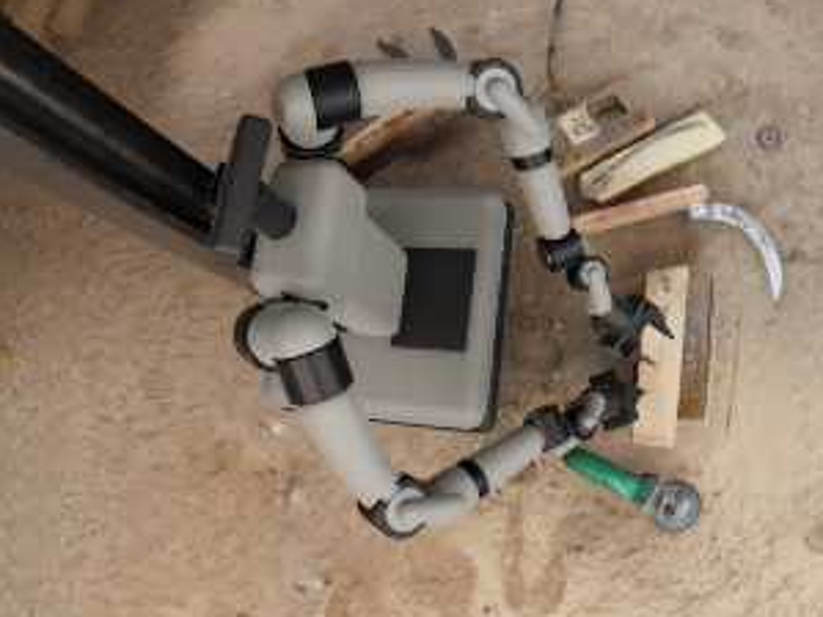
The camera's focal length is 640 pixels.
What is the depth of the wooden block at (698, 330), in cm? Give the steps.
True span ≈ 29.0 cm
Opposite edges: (691, 426), (703, 278)
Apparent span = √((703 - 691)² + (426 - 278)²) = 148 px
Distance from the camera = focal length × true span / apparent span = 640 × 29.0 / 148 = 125.4 cm
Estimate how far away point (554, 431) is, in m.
0.960
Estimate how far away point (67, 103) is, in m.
0.540
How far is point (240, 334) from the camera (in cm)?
82.6
